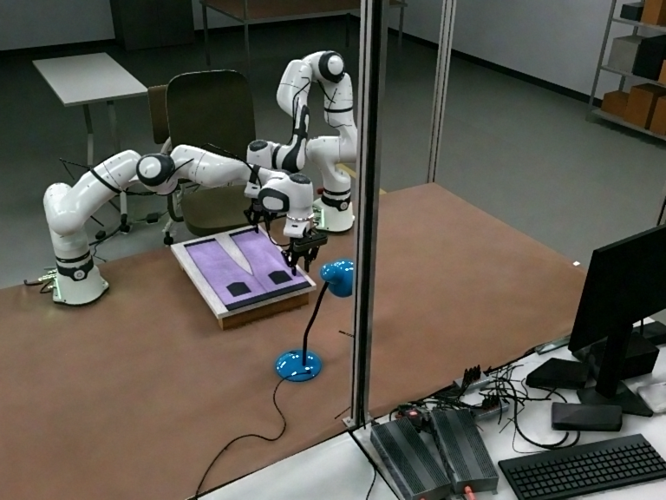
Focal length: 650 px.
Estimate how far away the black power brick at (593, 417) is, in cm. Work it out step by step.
Physical size ≈ 19.7 cm
Opposite edges: (550, 416), (621, 418)
Size in pixels = √((621 − 550)² + (418 − 416)²) = 71 px
Depth = focal length × physical size / size in pixels = 650 × 19.7 / 71 = 180.4 cm
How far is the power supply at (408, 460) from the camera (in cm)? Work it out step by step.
Physical size ≈ 11.7 cm
Opposite edges: (389, 473), (428, 449)
Size in pixels = √((428 − 389)² + (473 − 449)²) = 46 px
Depth = focal length × physical size / size in pixels = 650 × 11.7 / 46 = 165.3 cm
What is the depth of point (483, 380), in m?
1.93
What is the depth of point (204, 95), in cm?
338.6
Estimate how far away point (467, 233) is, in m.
2.74
